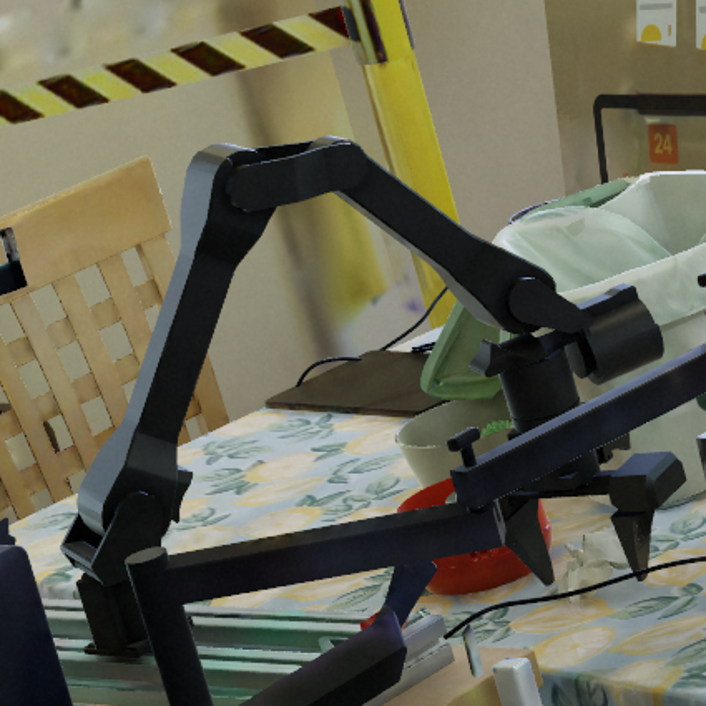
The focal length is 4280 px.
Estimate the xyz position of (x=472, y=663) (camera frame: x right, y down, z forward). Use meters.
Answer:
(0.087, 0.227, 3.126)

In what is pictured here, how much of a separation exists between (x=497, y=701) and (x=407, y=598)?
0.101m

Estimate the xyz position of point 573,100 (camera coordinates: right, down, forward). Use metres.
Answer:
(0.211, -0.242, 4.107)

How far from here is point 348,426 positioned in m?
4.175

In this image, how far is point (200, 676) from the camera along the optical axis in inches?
116.24

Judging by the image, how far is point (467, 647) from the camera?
312.3 cm

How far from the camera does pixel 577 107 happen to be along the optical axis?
13.465 ft

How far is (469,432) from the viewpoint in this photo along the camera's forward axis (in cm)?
286.4

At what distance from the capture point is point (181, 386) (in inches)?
129.52

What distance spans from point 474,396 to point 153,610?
98.1 centimetres

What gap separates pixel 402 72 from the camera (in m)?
4.936

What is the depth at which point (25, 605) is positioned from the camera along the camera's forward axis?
3.048 metres

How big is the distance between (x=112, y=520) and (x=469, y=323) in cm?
59.5

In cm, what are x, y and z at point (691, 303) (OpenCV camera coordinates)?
(28.2, -4.1, 357.4)

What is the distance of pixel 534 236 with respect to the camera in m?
3.721
